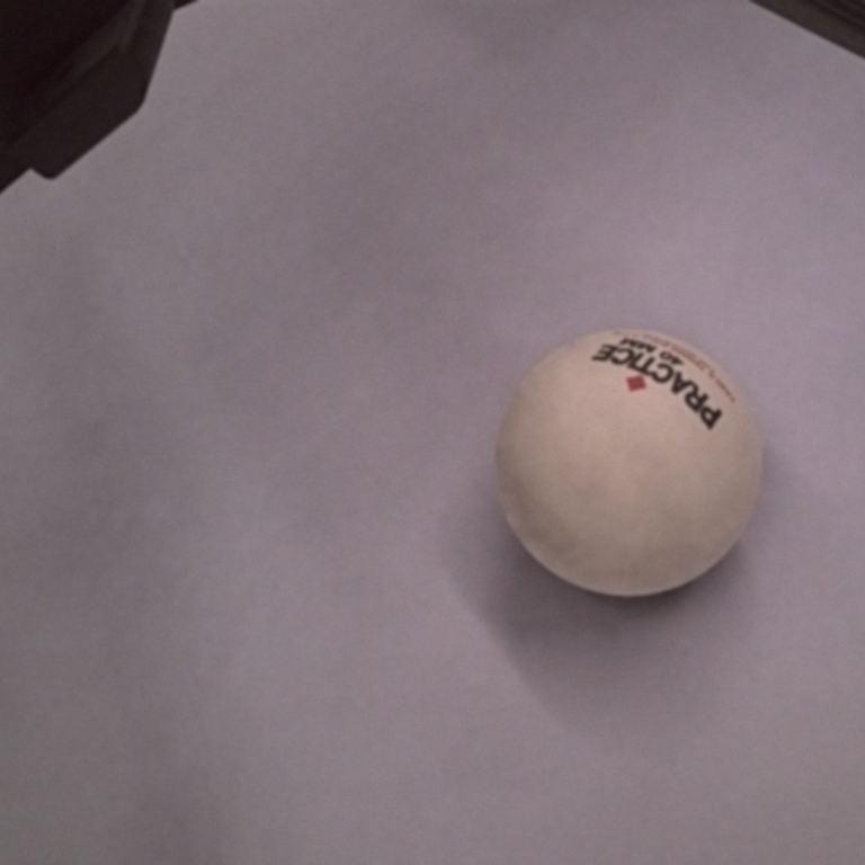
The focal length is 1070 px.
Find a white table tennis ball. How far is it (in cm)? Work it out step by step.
Position in the image: (585, 458)
Opposite edges: (533, 368), (721, 556)
Size in the image = sqrt((721 - 533)**2 + (556 - 368)**2) = 266 px
True size ~ 3.8 cm
Depth = focal length * true size / size in the image = 1070 * 3.8 / 266 = 15.3 cm
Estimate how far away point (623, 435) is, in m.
0.143
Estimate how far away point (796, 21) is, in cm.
146.7
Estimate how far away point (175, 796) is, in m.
0.160
